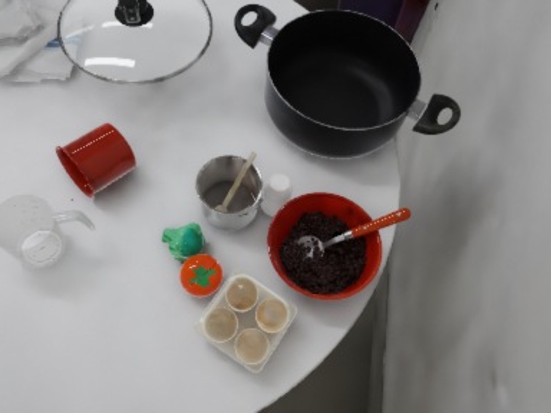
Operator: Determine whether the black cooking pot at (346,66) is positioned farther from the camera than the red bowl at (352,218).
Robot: Yes
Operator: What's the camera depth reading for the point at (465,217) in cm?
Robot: Its depth is about 98.8 centimetres.
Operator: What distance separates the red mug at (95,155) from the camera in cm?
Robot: I'd estimate 72.3 centimetres.
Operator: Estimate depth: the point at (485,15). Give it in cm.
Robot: It's about 107.9 centimetres away.
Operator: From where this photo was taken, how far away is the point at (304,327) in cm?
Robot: I'd estimate 72.1 centimetres.
